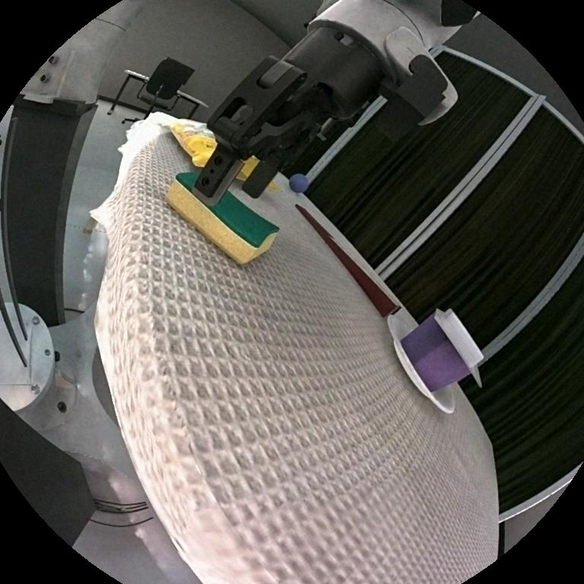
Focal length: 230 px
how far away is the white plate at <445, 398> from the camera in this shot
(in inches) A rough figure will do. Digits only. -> 10
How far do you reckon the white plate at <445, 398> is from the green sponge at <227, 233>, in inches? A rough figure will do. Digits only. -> 14
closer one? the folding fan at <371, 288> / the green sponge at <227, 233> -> green sponge
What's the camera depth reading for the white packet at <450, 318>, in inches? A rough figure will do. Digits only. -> 9
